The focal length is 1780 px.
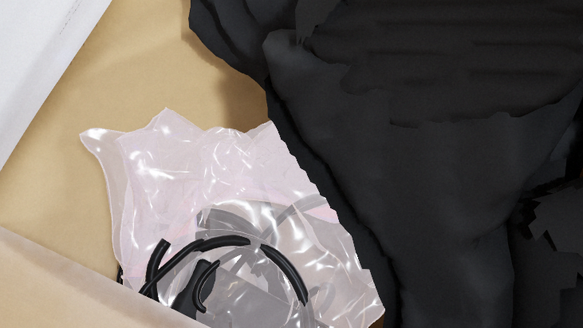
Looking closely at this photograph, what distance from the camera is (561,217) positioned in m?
0.64

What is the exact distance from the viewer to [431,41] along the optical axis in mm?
569

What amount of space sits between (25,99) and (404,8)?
11.86 inches

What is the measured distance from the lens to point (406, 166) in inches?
25.01

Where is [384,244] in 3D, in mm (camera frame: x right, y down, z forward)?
(35, 31, 675)

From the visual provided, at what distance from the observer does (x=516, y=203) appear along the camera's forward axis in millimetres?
658

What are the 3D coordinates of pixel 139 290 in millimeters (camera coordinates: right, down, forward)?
(-65, 54, 763)

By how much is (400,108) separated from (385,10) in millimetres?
59

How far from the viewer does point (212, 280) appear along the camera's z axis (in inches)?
30.43

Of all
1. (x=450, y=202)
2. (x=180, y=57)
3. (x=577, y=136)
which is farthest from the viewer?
(x=180, y=57)

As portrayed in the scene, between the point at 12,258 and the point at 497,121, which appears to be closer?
the point at 12,258

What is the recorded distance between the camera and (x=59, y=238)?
32.43 inches

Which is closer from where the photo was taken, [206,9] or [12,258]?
[12,258]

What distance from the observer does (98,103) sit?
2.767 feet

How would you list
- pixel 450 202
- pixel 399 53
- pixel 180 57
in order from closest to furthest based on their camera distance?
pixel 399 53 → pixel 450 202 → pixel 180 57

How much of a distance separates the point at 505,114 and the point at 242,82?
267 mm

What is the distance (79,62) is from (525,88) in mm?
327

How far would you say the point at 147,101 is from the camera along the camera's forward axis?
843mm

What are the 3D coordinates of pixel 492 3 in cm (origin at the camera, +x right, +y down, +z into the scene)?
(6.1, -4.8, 53.7)

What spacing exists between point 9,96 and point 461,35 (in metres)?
0.29

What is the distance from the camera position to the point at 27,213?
827mm

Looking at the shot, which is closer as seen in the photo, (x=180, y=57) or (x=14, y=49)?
(x=14, y=49)

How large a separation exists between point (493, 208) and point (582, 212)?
0.105 feet
